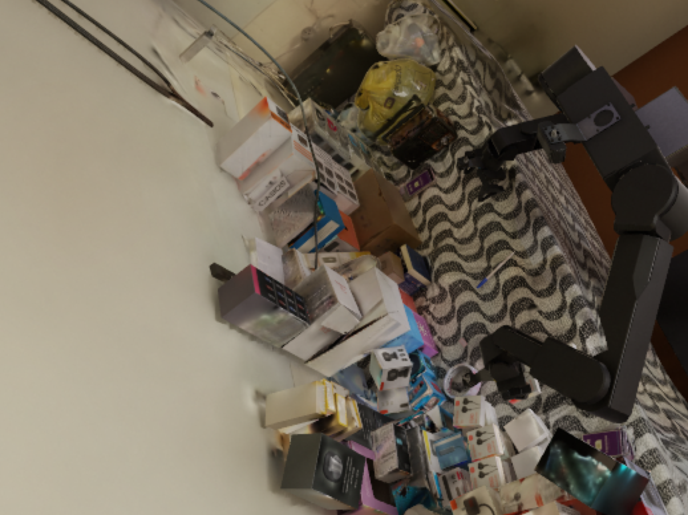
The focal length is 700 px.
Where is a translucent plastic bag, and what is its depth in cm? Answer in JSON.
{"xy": [425, 33], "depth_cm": 235.4}
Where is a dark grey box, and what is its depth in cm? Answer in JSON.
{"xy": [327, 477], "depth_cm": 148.9}
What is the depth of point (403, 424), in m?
1.79
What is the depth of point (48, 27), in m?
1.78
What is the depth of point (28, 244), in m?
1.33
